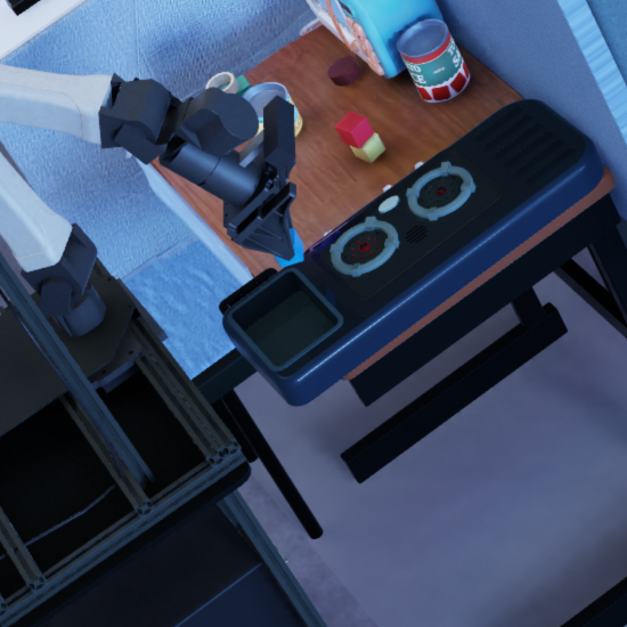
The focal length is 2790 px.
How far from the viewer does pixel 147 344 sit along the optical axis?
11.043 ft

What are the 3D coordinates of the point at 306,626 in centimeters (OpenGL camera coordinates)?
(-0.9, -38.8, -345.8)

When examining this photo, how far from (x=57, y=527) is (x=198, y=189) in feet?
1.763

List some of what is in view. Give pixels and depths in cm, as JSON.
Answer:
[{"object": "tomato sauce can", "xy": [428, 53], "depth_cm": 341.6}, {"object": "toy stove", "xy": [474, 189], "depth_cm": 326.9}]

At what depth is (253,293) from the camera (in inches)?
129.83

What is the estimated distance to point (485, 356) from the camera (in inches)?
160.39

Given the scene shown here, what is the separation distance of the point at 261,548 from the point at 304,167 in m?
0.504

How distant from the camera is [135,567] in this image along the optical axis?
345.0cm

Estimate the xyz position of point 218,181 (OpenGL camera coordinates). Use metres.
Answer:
(-0.107, 0.148, -3.145)

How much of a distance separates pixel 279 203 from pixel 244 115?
11.8 centimetres

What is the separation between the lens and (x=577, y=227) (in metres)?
3.286

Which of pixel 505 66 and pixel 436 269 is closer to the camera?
pixel 436 269

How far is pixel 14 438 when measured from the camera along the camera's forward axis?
134.27 inches

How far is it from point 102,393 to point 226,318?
0.696 ft

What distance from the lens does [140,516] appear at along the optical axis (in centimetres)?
319.3

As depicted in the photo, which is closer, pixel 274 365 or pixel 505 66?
pixel 274 365

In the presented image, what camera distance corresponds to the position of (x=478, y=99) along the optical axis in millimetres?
3447
